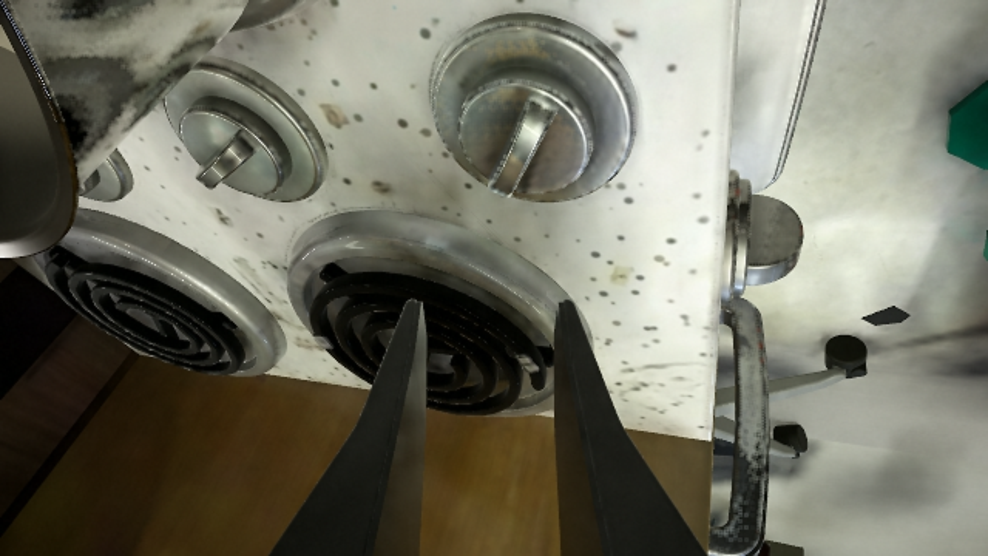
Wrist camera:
### Would a 8.9 centimetres advance of the TCP along its approach vector fall short of the door handle seen at x=743, y=507?
nope

### Fingertips to the oven knob seen at x=760, y=237: how far in cm? A rough figure will do. Leave out the unit.
15

### Tool tip moves 7 centimetres along its heading. Still short of the hob knob seen at x=536, y=138 afterwards?
nope

### Euclidean distance, fingertips → the spot at x=575, y=264 in cm? A rough figure will do. Leave out the unit.
8

### I need the approach-axis distance from the fingertips to the spot at x=108, y=260. Answer in cm. A rough figure will do. Leave out the unit.
12

### Hey, is the spot at x=621, y=44 within 14 centimetres of your fingertips right now?
yep

### Which way, and how far, should the hand shift sideways to be centered on the door handle seen at x=743, y=507 in cm? A rough figure will do. Leave out the unit. Positive means right.
12

